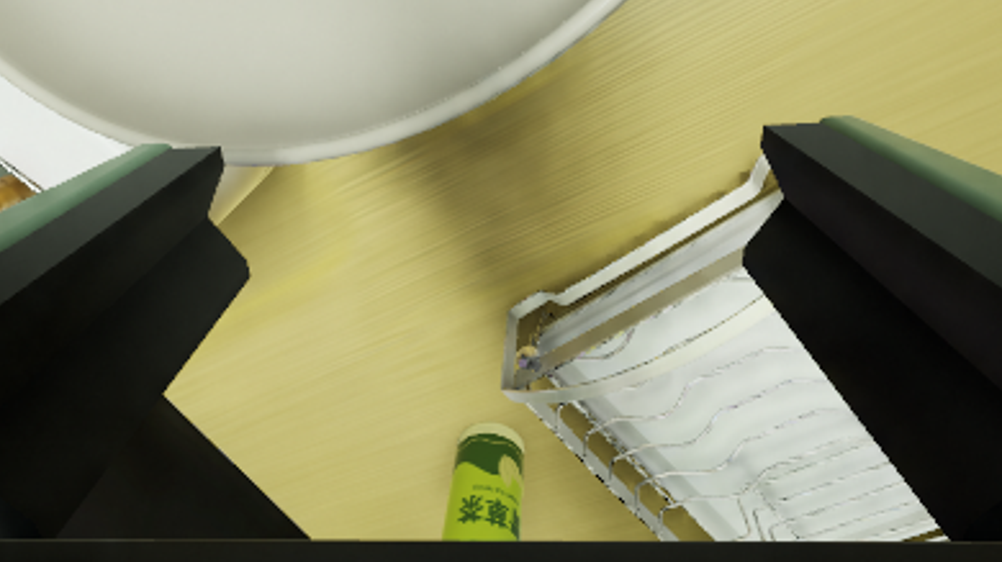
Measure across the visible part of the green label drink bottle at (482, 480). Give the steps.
Real span ~ 6.1 cm
Edges: (452, 479), (524, 483)
Apparent span = sqrt((524 - 452)**2 + (483 - 479)**2) = 72 px
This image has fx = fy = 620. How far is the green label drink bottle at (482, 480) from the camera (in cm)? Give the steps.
Depth = focal length * real span / apparent span = 620 * 6.1 / 72 = 52.5 cm
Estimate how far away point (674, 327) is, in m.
0.48
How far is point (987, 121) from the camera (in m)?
0.39
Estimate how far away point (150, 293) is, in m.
0.08
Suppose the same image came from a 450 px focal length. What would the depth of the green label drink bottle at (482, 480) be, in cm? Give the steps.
Depth = focal length * real span / apparent span = 450 * 6.1 / 72 = 38.1 cm
